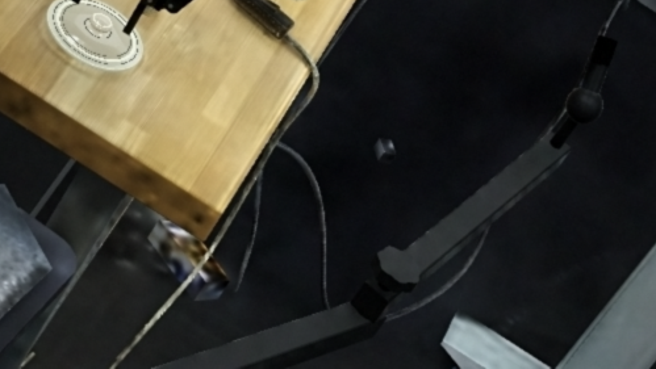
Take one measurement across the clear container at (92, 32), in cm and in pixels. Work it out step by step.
True size: about 9.3 cm
Edge pixels: (47, 10), (141, 57)
Size in pixels = sqrt((141 - 47)^2 + (57 - 10)^2) = 105 px
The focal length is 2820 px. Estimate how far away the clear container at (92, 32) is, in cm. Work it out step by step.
Depth = focal length * true size / size in pixels = 2820 * 9.3 / 105 = 249.8 cm
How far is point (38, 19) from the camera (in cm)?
247.4
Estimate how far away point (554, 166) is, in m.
1.952
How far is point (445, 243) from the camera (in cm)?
181.9
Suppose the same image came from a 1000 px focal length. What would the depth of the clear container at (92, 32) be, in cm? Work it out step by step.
Depth = focal length * true size / size in pixels = 1000 * 9.3 / 105 = 88.6 cm
